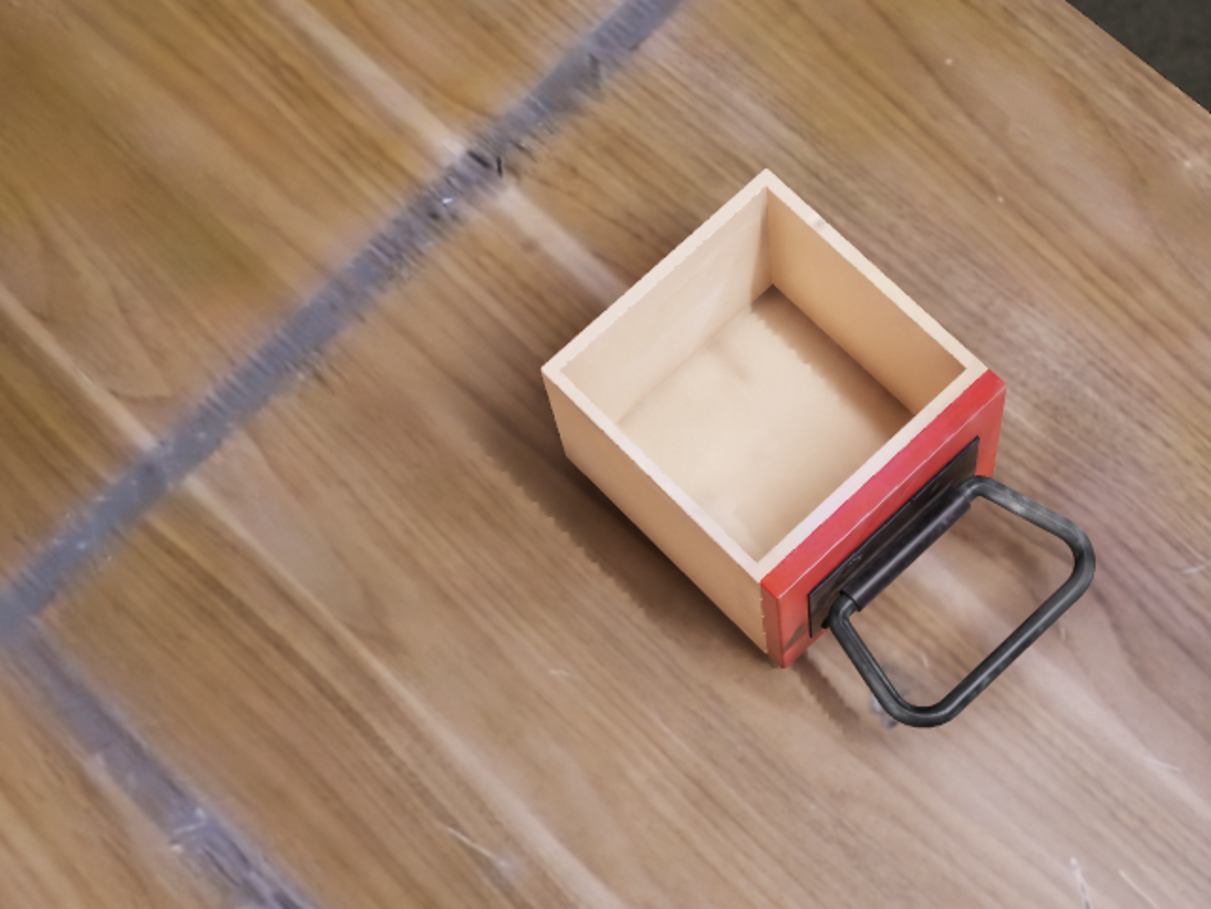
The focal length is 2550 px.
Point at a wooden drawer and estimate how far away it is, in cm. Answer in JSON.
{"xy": [689, 402], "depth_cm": 99.4}
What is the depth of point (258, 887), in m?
0.94
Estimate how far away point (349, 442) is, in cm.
100.3
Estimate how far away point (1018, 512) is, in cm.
92.1
